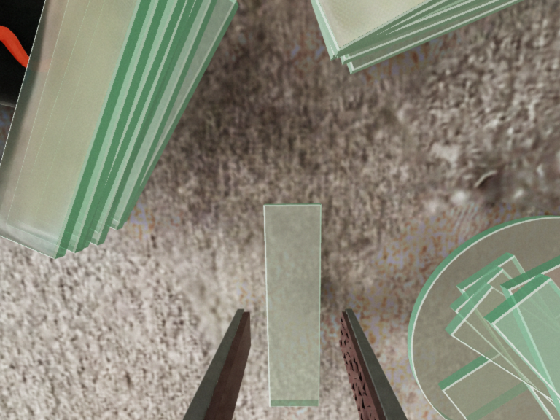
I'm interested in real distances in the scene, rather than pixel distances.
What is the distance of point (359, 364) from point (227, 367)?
0.155 feet

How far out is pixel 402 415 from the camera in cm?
6.3

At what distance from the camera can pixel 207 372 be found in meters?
0.08

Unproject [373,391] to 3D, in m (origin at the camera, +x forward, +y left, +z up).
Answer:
(0.071, -0.030, -0.057)

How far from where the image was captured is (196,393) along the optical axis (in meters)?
0.07

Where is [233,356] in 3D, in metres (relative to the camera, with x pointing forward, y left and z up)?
(0.089, 0.016, -0.055)

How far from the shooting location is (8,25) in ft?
0.31

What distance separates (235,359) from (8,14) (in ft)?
0.50

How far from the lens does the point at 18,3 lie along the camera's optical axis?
0.10m

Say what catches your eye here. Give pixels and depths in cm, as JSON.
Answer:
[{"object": "single glass strip", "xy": [295, 354], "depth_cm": 13.3}]

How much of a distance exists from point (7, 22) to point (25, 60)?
12mm

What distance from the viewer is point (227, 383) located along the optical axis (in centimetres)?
8.0

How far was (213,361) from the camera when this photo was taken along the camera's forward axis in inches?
3.41

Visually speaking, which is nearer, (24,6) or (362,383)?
(362,383)

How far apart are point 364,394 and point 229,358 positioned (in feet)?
0.16

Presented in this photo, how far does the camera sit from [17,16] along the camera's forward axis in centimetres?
9.6

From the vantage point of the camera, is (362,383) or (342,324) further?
(342,324)
